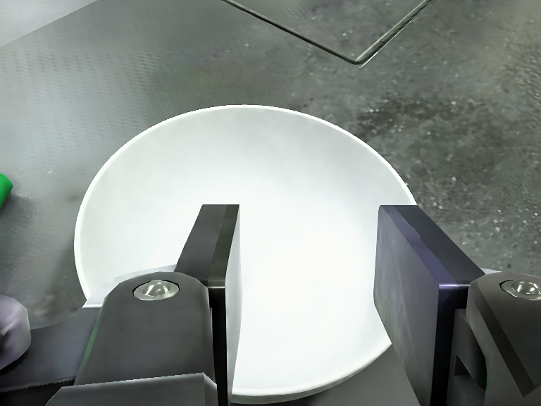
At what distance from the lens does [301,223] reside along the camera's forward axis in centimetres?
32.2

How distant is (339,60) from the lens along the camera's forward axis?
45.5 cm

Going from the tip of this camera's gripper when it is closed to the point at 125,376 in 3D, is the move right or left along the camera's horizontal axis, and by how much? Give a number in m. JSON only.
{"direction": "left", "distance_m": 0.020}

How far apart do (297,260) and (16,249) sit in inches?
6.70

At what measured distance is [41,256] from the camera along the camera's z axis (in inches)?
12.00

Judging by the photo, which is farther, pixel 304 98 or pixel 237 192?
pixel 304 98

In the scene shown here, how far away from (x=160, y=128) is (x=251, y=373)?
14.2 centimetres

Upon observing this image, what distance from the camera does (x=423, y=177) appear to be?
0.372 meters

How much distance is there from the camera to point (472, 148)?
0.396 metres

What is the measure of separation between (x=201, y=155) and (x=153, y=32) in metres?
0.202

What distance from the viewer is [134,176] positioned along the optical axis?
11.30 inches

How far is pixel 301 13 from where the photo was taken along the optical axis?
19.64 inches

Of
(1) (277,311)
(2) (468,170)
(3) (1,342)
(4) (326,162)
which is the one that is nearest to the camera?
(3) (1,342)

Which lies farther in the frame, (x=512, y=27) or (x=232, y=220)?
(x=512, y=27)

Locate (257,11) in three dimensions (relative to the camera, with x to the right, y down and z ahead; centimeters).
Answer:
(-1.3, -18.7, 49.4)

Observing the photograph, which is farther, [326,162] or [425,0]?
[425,0]

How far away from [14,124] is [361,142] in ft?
0.836

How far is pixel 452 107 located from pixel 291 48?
0.151 metres

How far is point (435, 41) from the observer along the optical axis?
48.6cm

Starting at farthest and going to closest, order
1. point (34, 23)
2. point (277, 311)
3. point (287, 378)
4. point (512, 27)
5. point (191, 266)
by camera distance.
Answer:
point (512, 27) → point (34, 23) → point (277, 311) → point (287, 378) → point (191, 266)

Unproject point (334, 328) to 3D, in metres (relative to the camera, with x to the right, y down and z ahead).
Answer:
(0.035, 0.068, 0.277)

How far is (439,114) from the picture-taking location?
0.418m

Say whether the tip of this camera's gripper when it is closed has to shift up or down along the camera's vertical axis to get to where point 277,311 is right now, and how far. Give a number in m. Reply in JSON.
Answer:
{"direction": "down", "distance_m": 0.051}

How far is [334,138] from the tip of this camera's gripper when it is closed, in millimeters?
205

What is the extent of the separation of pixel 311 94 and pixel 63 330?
38.0 cm

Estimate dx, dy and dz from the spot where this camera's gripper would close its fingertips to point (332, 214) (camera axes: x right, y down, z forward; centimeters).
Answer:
(3.1, -0.3, 21.3)

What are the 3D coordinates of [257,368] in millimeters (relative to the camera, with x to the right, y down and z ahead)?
(-7, 85, 260)
